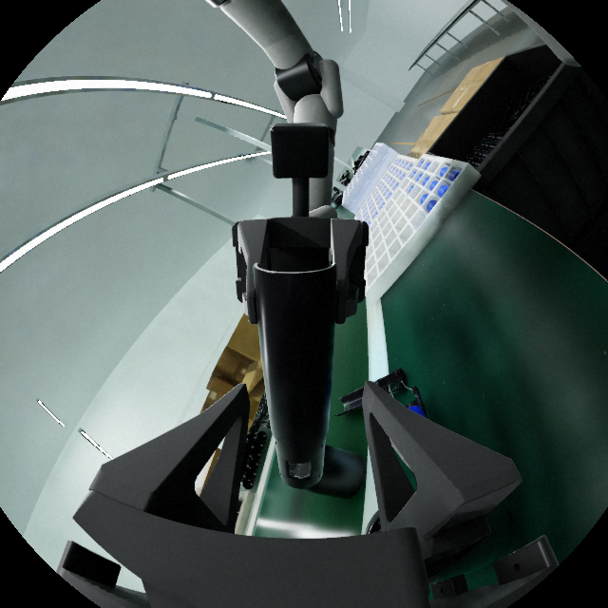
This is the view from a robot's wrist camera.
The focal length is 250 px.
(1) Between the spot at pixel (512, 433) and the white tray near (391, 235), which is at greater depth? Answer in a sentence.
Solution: Looking at the spot at pixel (512, 433) and the white tray near (391, 235), the one further back is the white tray near (391, 235).
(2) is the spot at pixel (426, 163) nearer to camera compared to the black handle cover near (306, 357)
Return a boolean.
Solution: false
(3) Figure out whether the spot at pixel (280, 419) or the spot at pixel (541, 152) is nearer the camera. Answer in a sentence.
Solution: Looking at the spot at pixel (541, 152) and the spot at pixel (280, 419), what sits nearer the lens is the spot at pixel (280, 419).
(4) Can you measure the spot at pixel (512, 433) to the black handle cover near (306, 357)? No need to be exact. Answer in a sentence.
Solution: The spot at pixel (512, 433) and the black handle cover near (306, 357) sit about 0.20 metres from each other.
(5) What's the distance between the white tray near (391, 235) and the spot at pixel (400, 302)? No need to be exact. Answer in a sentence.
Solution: Between the white tray near (391, 235) and the spot at pixel (400, 302), the distance is 0.20 metres.
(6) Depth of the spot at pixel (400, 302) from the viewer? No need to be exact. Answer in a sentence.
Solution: The camera sees the spot at pixel (400, 302) at a depth of 0.44 metres.
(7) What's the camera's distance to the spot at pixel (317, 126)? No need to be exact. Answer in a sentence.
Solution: The camera sees the spot at pixel (317, 126) at a depth of 0.14 metres.
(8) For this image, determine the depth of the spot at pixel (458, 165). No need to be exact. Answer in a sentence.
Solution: Looking through the camera, the spot at pixel (458, 165) is about 0.36 metres away.
